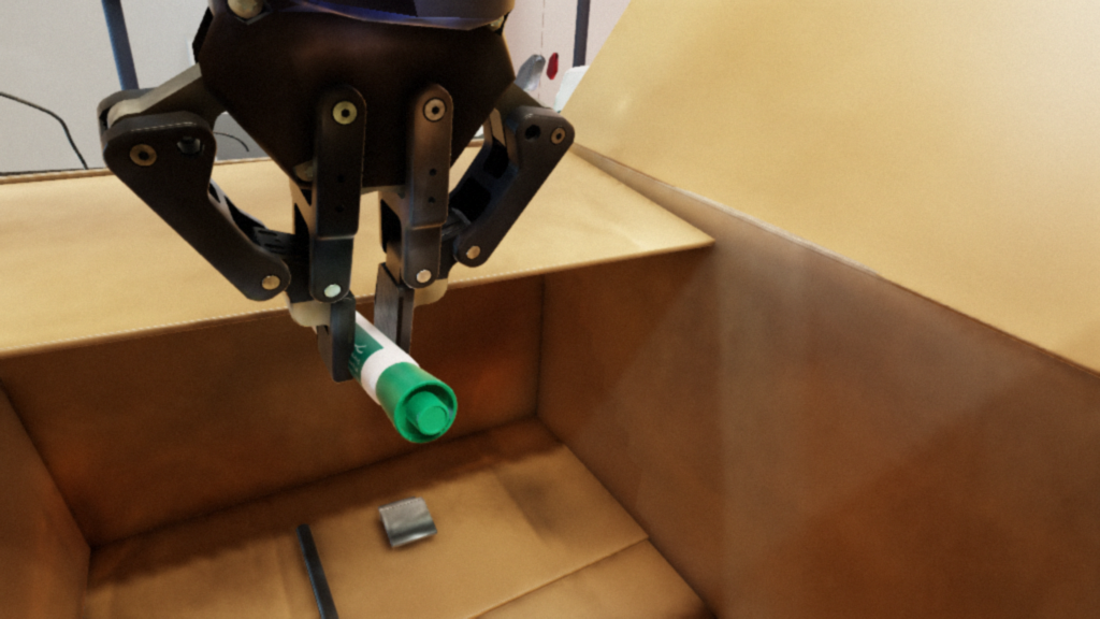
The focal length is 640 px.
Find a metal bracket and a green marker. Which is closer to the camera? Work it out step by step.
Metal bracket: at (405, 520), depth: about 44.7 cm
Green marker: at (375, 356), depth: about 20.5 cm
Compare the depths: 20.5 < 44.7
Closer to the camera: green marker
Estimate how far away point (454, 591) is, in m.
0.41
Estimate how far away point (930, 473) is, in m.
0.27
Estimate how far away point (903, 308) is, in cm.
26.2
